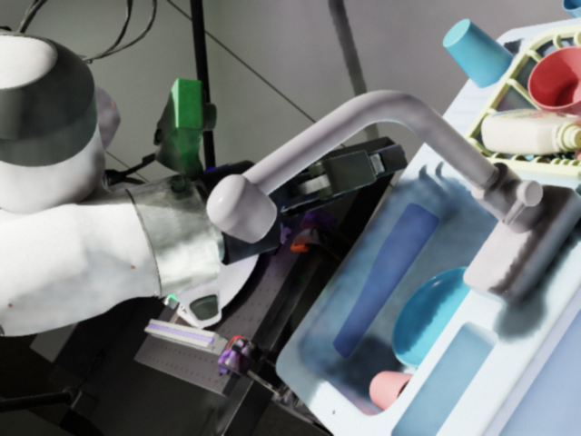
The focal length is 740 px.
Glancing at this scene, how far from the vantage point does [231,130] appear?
7.872ft

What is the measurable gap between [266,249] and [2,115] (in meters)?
0.219

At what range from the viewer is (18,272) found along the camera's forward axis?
20.09 inches

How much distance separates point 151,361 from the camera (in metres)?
1.332

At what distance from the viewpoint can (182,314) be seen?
1.255 meters

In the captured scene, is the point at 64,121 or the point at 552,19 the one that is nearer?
the point at 64,121

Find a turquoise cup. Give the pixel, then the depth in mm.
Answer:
(467, 43), 637 mm

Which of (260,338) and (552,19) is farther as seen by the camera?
(552,19)

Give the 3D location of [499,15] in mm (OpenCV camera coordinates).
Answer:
(416, -402, 1472)

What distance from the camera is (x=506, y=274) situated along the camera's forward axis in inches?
18.49

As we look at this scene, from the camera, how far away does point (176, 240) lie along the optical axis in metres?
0.541

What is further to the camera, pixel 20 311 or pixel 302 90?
pixel 302 90

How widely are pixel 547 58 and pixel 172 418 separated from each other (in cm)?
79.2

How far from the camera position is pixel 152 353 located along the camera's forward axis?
135.5 centimetres

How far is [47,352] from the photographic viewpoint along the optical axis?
1.680 metres

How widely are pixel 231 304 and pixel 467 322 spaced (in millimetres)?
724

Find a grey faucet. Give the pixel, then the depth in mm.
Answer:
(549, 207), 475 mm

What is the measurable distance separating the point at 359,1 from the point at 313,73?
333 millimetres

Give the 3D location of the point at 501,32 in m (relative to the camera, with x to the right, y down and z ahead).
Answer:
(0.430, -0.378, 1.508)
